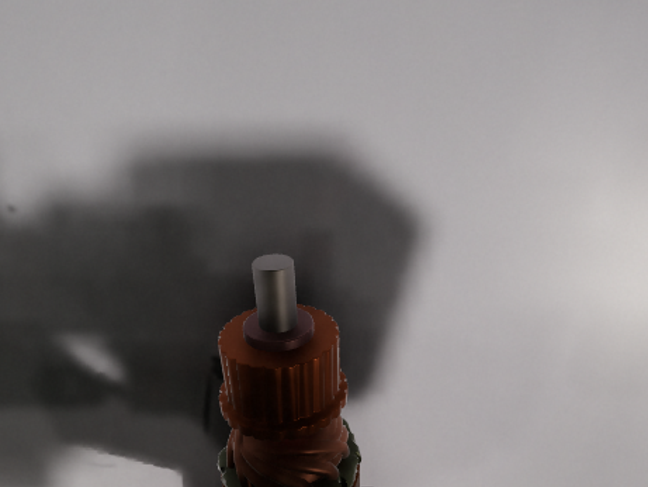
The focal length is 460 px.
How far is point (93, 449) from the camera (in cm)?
12.8
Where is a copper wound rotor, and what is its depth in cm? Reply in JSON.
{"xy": [283, 368], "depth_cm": 8.0}
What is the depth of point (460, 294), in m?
0.107
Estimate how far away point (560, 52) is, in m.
0.084
